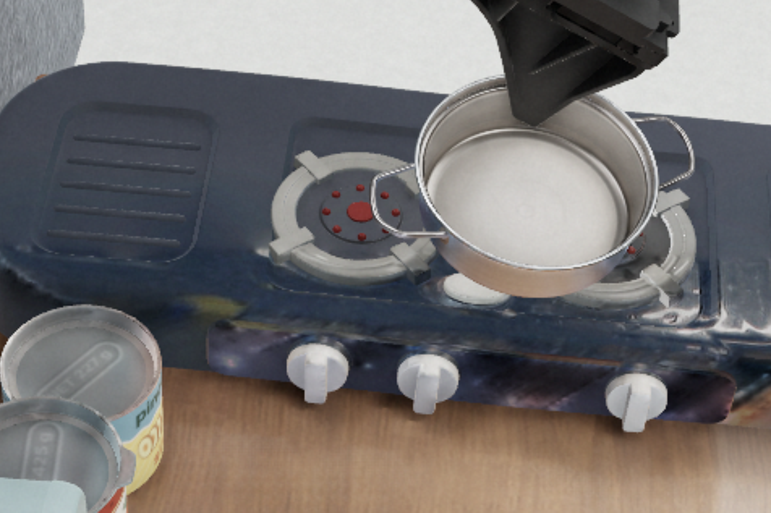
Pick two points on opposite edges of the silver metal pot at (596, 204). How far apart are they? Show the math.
Real size ≈ 10.2 cm
Edge pixels: (440, 102), (623, 254)
Size in the image = √((623 - 440)² + (254 - 102)²) = 238 px
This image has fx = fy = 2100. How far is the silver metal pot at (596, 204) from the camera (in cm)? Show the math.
Depth = focal length × real size / size in the image = 2100 × 10.2 / 238 = 90.0 cm
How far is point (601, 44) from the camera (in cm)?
81.4
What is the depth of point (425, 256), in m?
0.935
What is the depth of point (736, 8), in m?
2.242
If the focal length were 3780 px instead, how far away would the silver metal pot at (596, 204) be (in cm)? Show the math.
Depth = focal length × real size / size in the image = 3780 × 10.2 / 238 = 162.0 cm
